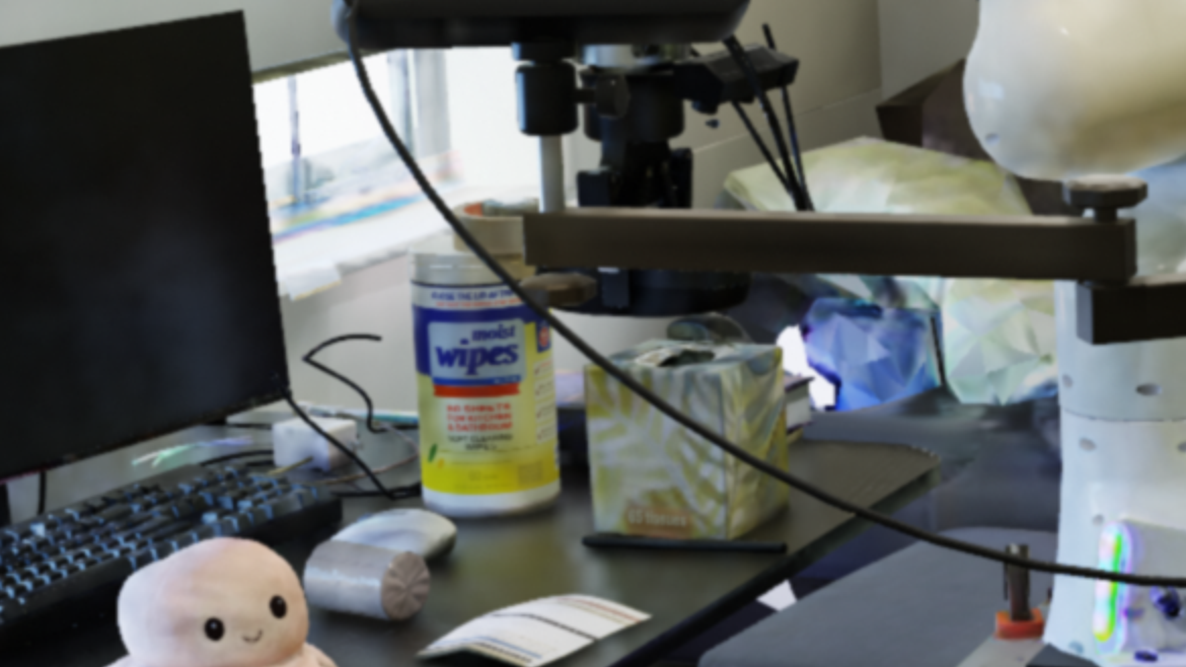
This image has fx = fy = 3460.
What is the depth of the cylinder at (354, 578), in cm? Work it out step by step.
Real size ≈ 9.0 cm
Opposite edges: (304, 570), (429, 590)
Size in pixels = √((429 - 304)² + (590 - 570)²) = 127 px
Depth = focal length · real size / size in pixels = 3460 · 9.0 / 127 = 245.2 cm
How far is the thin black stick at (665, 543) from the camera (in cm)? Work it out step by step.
Real size ≈ 16.0 cm
Opposite edges: (582, 541), (788, 548)
Size in pixels = √((788 - 582)² + (548 - 541)²) = 206 px
Depth = focal length · real size / size in pixels = 3460 · 16.0 / 206 = 268.7 cm
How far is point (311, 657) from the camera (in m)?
2.206
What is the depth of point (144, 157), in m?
2.622
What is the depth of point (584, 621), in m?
2.347
